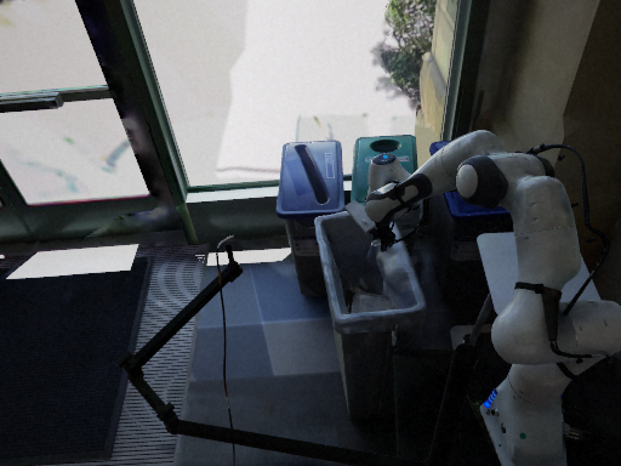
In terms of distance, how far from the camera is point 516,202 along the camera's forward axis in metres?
0.981

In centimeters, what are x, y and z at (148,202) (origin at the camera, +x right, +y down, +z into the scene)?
(-90.4, -17.3, 281.7)

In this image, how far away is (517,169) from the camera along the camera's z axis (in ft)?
3.328

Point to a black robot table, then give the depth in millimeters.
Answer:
[448,390], 634 millimeters

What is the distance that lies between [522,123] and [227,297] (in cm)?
160.7

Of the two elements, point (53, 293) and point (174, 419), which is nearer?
point (174, 419)

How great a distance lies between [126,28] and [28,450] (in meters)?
1.776

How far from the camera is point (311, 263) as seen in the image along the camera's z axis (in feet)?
7.750

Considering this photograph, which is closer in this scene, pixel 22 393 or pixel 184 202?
pixel 22 393

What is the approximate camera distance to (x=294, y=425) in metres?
2.098

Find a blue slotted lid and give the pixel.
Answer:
[325, 160]

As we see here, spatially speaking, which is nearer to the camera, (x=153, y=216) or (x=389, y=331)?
(x=389, y=331)

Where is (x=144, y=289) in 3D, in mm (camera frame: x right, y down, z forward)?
(-878, 299, 2676)

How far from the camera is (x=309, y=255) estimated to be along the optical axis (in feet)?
7.587

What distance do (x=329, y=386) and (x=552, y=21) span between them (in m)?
1.663

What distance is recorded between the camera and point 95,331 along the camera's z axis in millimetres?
2500

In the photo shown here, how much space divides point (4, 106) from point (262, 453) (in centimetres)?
191.5

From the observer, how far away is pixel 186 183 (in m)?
2.714

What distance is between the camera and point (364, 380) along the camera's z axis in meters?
1.844
